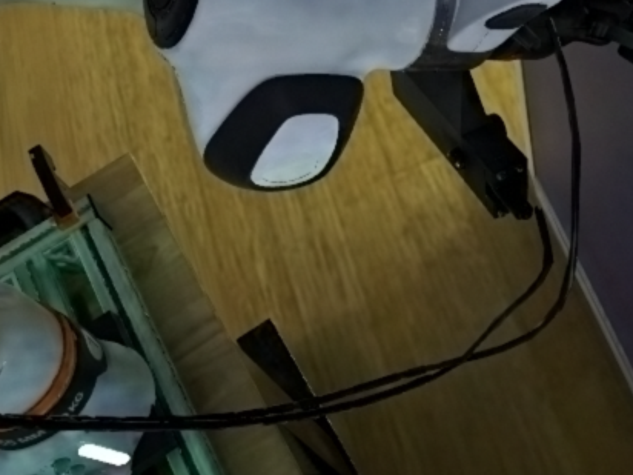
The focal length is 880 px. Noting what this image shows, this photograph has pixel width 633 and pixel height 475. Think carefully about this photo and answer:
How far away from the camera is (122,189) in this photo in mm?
1126

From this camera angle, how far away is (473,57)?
47.4 centimetres

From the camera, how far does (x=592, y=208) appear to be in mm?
1307

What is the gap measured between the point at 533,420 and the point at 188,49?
1.374 meters

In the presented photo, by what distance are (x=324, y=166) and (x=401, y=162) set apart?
1434 millimetres

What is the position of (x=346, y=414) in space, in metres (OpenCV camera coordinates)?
(0.059, 0.340, 1.741)

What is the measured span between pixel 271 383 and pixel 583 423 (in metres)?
0.677

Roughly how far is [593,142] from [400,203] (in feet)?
2.594

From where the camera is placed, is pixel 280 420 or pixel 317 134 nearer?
pixel 317 134

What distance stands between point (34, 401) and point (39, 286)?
307 mm

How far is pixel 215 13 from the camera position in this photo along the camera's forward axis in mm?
400

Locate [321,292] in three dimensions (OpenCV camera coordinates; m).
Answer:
(0.012, 0.114, 1.855)

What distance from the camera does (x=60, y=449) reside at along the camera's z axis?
2.764 ft

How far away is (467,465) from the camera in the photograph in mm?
1642

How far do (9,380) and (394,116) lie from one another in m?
1.368

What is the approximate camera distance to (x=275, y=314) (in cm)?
186.5

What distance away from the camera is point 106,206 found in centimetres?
112.0

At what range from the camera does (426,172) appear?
6.220ft

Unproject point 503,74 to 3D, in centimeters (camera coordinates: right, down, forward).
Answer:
(41.8, -36.4, 193.9)
